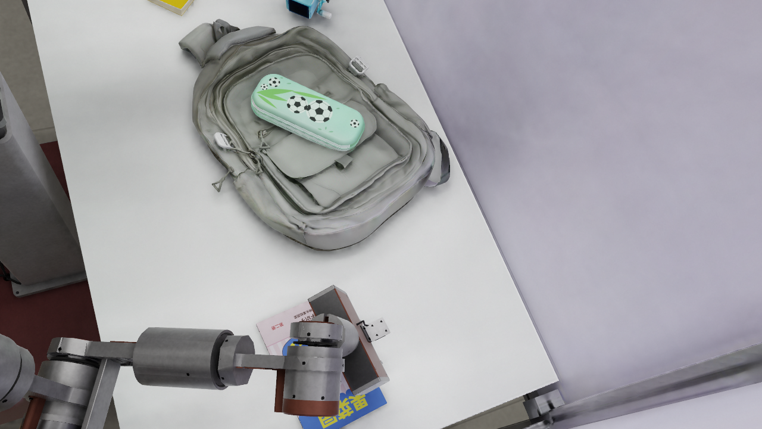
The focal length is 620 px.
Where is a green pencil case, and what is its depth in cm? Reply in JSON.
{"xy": [347, 123], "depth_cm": 113.2}
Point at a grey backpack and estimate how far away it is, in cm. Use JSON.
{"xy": [308, 196], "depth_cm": 109.7}
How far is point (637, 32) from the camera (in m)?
0.738
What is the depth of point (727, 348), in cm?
73.4
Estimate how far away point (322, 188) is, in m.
1.097
